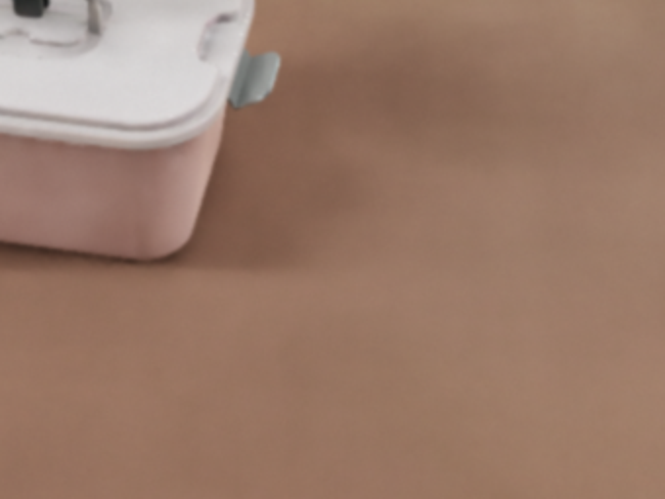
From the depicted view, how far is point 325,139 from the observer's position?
4.705 ft

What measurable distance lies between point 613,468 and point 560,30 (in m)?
0.534

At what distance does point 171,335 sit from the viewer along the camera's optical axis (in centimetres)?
125.5

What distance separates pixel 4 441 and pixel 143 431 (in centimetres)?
9.7

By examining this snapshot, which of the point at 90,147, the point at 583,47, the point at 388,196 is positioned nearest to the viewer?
the point at 90,147

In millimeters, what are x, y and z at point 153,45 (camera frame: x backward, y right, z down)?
(-1255, -135, -153)

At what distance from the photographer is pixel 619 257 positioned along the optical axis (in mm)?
1341

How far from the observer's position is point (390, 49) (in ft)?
5.033

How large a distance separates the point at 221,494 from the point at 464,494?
169 millimetres

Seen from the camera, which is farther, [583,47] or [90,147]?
[583,47]

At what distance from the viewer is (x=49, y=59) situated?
4.067ft

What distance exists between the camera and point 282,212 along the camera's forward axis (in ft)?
4.472

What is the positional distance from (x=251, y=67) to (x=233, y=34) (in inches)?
1.26

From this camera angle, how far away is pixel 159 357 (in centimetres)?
123.9

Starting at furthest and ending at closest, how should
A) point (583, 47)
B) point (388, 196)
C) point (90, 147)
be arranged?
1. point (583, 47)
2. point (388, 196)
3. point (90, 147)

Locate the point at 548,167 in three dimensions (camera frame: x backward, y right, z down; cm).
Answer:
(-142.0, 18.5, -7.0)

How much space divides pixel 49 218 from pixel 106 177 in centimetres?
7.5

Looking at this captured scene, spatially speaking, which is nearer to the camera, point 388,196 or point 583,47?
point 388,196

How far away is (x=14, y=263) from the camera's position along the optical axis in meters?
1.306

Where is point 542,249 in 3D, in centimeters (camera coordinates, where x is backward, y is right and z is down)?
(-134.4, 17.1, 0.0)

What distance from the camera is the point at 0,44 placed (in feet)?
4.137

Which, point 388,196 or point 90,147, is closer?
point 90,147

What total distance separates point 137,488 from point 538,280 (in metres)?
0.371
